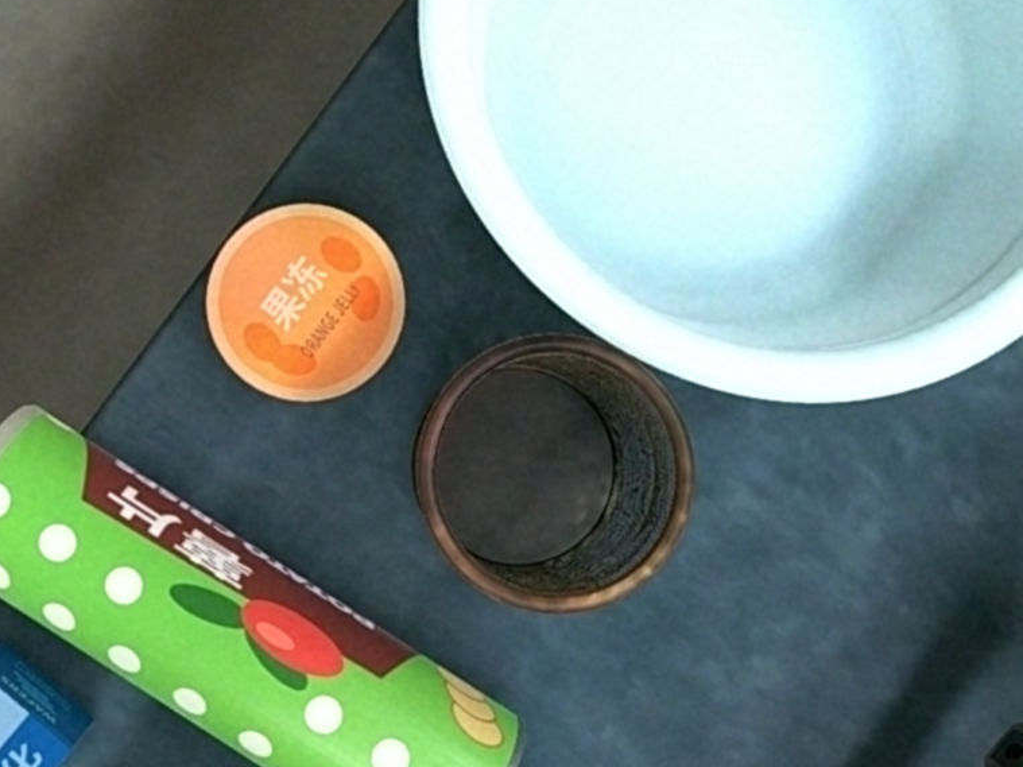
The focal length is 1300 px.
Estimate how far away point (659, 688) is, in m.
0.540
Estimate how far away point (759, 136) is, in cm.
55.8
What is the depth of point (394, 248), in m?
0.553
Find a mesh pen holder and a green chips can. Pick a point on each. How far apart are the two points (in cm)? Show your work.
Mesh pen holder: pixel (537, 452), depth ≈ 54.4 cm
Green chips can: pixel (303, 661), depth ≈ 47.2 cm
Offset across the image ≈ 11.9 cm
Depth offset = 54.4 − 47.2 = 7.2 cm
Total distance = √(offset across the image² + depth offset²) = √(11.9² + 7.2²) = 13.9 cm
